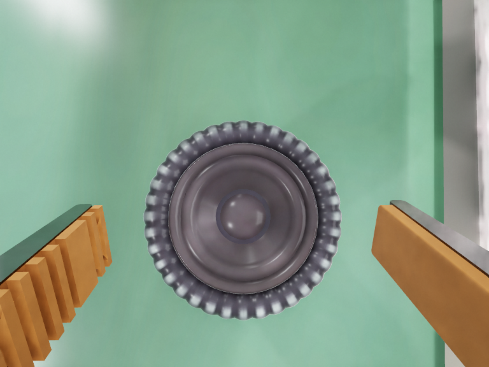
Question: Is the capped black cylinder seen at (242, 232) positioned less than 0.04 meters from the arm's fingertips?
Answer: yes

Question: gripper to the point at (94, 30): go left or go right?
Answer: left

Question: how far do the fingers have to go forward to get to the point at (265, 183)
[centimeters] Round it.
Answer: 2 centimeters

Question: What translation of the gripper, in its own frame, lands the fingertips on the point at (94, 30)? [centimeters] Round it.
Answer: left: 9 centimeters / up: 7 centimeters / forward: 14 centimeters

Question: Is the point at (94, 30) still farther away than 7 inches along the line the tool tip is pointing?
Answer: no

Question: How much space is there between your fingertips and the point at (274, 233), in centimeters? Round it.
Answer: 2 centimeters

